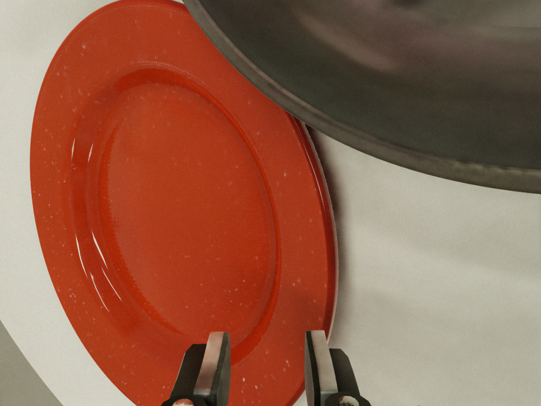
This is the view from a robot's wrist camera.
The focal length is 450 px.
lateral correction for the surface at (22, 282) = left
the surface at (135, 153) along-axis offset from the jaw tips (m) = 0.146
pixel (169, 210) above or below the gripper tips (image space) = above
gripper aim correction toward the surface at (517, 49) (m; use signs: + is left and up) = (-0.085, 0.104)
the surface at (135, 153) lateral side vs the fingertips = left
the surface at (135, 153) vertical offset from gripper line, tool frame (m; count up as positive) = 0.055
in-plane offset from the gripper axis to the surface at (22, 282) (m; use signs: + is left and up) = (0.238, -0.082)
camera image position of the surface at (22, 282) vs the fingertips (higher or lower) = higher
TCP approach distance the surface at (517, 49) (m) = 0.016
